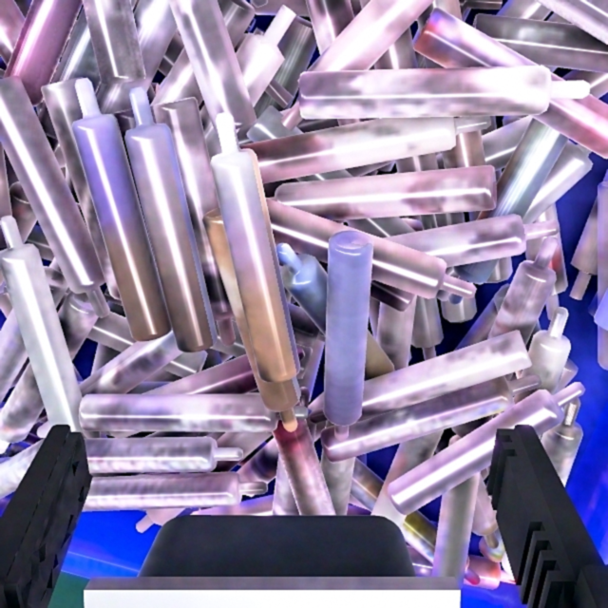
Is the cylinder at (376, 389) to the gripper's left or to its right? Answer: Right.
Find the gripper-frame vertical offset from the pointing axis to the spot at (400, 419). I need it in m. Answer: Down 0.032 m.
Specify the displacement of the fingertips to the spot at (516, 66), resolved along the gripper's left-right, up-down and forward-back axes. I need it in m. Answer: Right 0.052 m / up 0.064 m / forward 0.062 m.
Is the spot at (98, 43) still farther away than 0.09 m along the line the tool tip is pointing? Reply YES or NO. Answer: NO.
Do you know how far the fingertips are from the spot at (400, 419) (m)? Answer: Approx. 0.067 m.
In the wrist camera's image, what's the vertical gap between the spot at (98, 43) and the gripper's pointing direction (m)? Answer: Up 0.069 m.
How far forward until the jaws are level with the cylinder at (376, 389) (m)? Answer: Approx. 0.053 m.
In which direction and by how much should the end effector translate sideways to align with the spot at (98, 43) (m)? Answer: Left 0.045 m.
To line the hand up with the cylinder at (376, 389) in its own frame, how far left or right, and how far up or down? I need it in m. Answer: Right 0.023 m / down 0.023 m.
